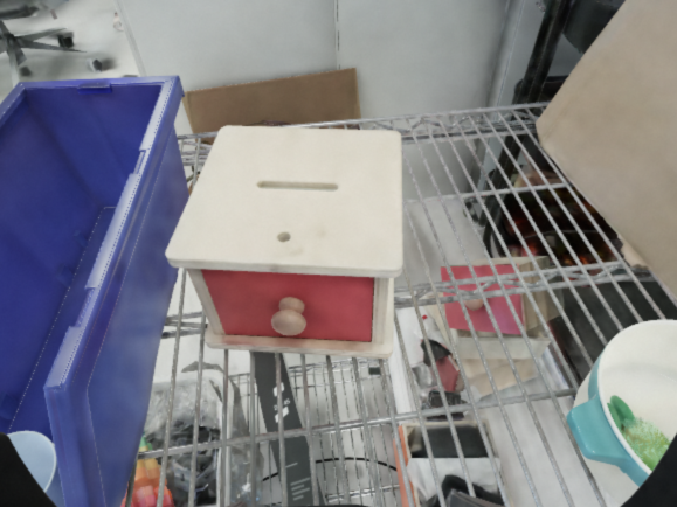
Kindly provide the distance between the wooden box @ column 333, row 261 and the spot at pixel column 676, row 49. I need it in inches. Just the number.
15.1
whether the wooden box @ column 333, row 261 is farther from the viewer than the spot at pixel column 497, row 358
Nope.
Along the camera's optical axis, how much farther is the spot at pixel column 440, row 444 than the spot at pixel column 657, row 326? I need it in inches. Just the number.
13.7
